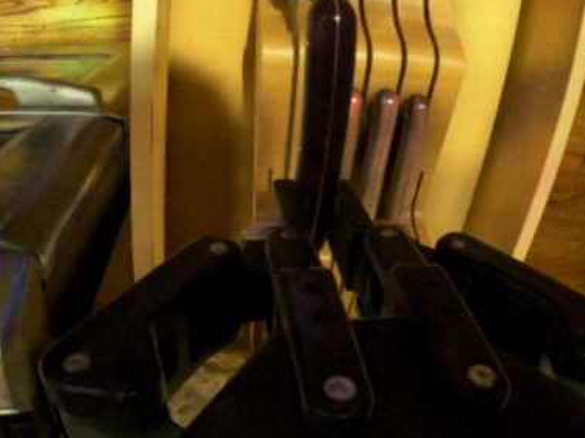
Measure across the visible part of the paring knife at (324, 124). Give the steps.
Real size ~ 1.4 cm
Edge pixels: (301, 123), (347, 126)
Size in pixels = sqrt((347 - 301)**2 + (126 - 123)**2) = 46 px
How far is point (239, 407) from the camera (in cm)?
7.8
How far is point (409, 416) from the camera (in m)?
0.075
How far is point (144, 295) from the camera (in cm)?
10.1
